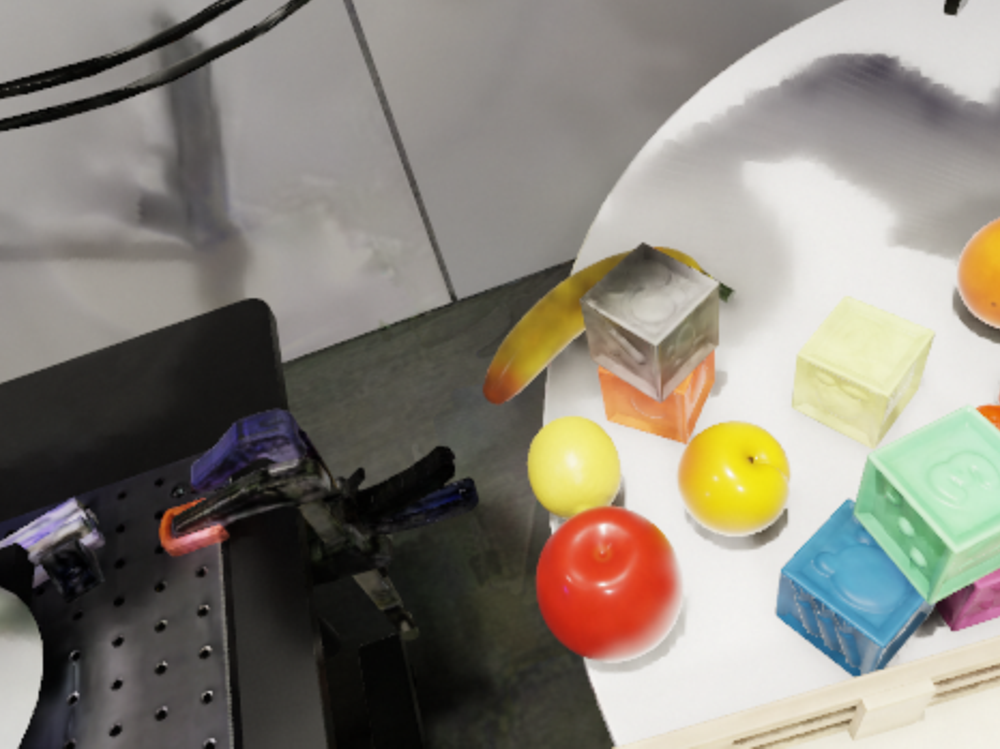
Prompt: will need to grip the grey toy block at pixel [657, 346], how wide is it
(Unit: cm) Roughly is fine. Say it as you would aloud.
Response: Eight centimetres.

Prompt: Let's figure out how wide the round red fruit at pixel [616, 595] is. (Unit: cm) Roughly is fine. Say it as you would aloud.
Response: Seven centimetres.

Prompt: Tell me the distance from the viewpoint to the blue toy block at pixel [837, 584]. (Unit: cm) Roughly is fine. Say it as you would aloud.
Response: Thirty-nine centimetres.

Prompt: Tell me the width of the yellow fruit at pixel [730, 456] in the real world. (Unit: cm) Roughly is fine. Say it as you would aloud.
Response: Six centimetres.

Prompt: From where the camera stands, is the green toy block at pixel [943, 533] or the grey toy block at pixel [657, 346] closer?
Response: The green toy block.

